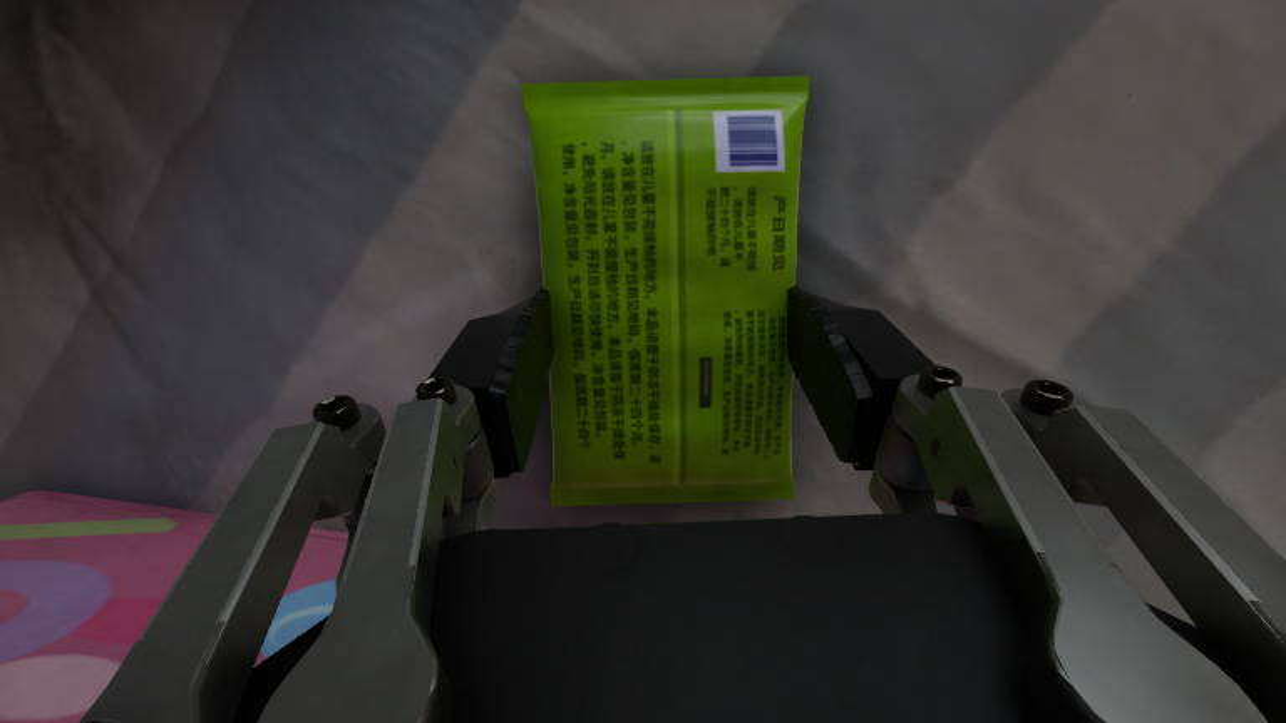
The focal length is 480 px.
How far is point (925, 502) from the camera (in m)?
0.07
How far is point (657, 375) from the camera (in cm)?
11.8
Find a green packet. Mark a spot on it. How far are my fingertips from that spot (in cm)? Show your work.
Where the fingertips would meet: at (665, 293), depth ~ 13.5 cm
Green packet: at (658, 295), depth ~ 11.4 cm
Forward = object depth - fingertip depth = 11.4 - 13.5 = -2.1 cm
Right of the fingertips ~ -0.3 cm
Down from the fingertips ~ 0.3 cm
Straight-line distance = sqrt(forward**2 + right**2 + down**2) = sqrt((-2.1)**2 + (-0.3)**2 + 0.3**2) = 2.1 cm
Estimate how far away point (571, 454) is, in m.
0.13
